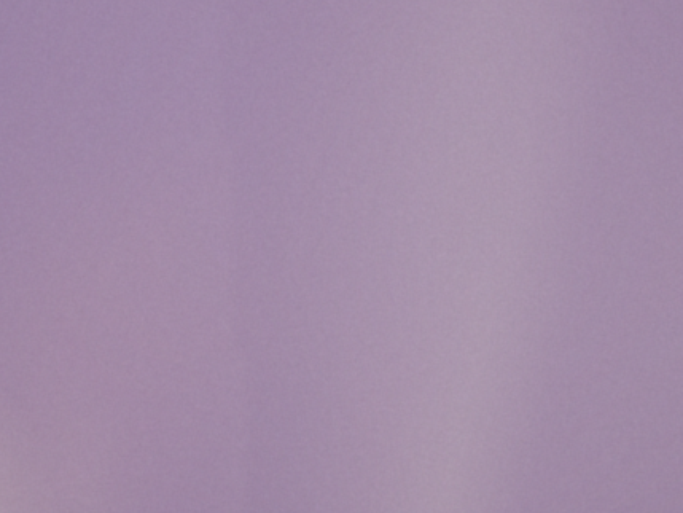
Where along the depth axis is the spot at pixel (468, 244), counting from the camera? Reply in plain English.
The distance from the camera to the spot at pixel (468, 244) comes out to 52.6 cm.

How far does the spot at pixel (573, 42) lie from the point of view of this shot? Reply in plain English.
From the lens, the spot at pixel (573, 42) is about 51.8 cm away.

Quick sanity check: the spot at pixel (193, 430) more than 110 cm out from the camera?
No.

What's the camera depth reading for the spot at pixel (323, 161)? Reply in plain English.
The camera sees the spot at pixel (323, 161) at a depth of 53.0 cm.

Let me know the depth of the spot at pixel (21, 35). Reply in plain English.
Seen from the camera, the spot at pixel (21, 35) lies at a depth of 53.9 cm.

